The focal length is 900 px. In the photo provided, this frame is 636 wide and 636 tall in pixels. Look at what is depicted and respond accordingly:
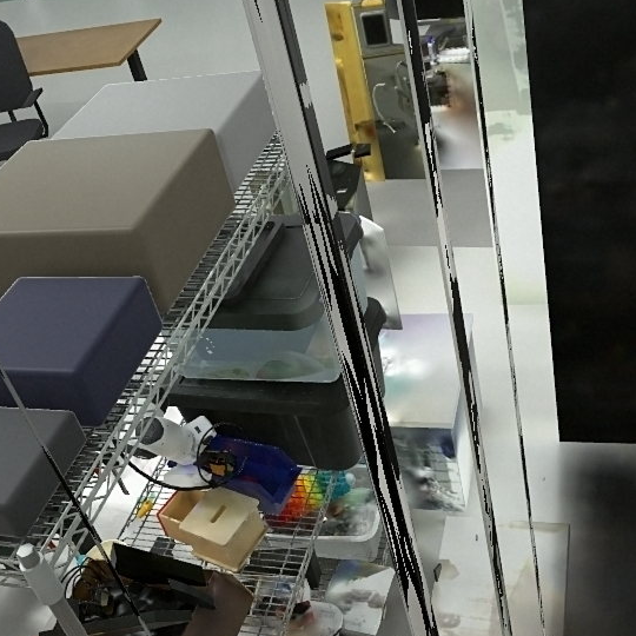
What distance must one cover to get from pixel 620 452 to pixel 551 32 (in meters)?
1.56

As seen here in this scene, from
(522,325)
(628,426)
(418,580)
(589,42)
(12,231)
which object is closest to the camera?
(418,580)

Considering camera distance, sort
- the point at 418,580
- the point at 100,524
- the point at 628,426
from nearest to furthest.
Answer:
the point at 418,580, the point at 628,426, the point at 100,524

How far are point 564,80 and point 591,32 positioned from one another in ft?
0.48

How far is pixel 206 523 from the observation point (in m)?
2.22

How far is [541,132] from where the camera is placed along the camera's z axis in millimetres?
2559

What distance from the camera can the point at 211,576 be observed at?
77.46 inches

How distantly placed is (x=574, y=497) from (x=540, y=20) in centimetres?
160.8

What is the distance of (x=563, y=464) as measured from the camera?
3223 mm

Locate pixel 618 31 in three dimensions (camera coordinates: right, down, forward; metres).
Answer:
(0.781, -0.744, 2.331)

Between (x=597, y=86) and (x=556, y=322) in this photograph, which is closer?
(x=597, y=86)

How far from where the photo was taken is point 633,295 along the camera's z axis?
9.296ft

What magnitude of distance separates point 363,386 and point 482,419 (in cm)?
274.2

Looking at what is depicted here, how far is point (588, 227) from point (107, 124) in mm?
1470

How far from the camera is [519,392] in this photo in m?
3.55

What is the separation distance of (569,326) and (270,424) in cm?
115.7

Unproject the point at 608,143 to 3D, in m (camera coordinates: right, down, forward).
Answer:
(0.817, -0.492, 2.532)

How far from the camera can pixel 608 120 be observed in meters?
2.49

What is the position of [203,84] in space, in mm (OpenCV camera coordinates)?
(-272, -553, 2117)

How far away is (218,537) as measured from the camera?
2.18 meters

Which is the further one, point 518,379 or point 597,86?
point 518,379

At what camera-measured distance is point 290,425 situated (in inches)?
92.07

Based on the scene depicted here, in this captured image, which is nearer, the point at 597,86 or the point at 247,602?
the point at 247,602
